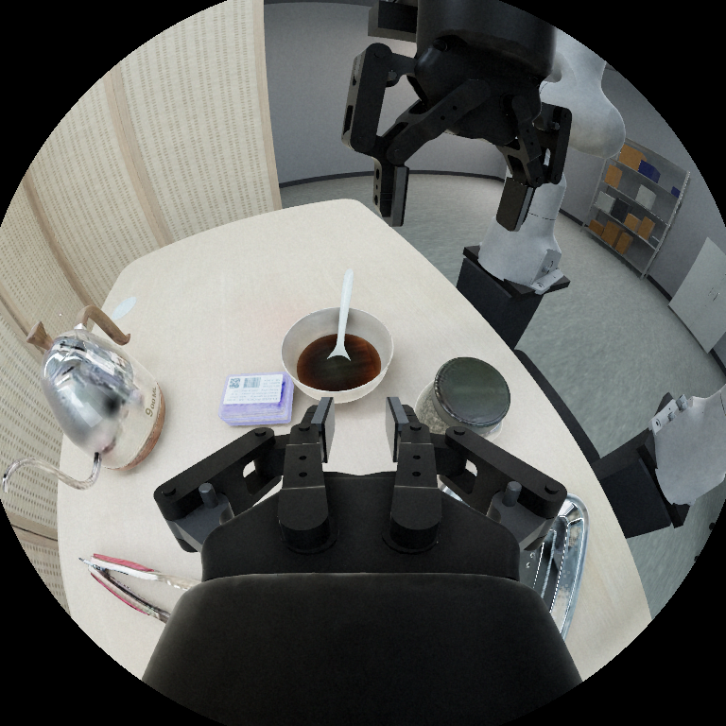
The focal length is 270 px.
Input: For alignment with the purple plastic box at pixel (x=250, y=389), would you move the gripper left or right?
Output: Left
Input: What left-right and up-down translation of the end effector aligns it with the silver kettle at pixel (x=86, y=389), leaving depth alone?
Output: 26.7 centimeters to the left, 0.2 centimeters up
Input: how far should the hand go to the side and up or down to be in front of the white spoon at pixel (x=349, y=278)
Output: 1.3 centimeters to the left, 9.0 centimeters up
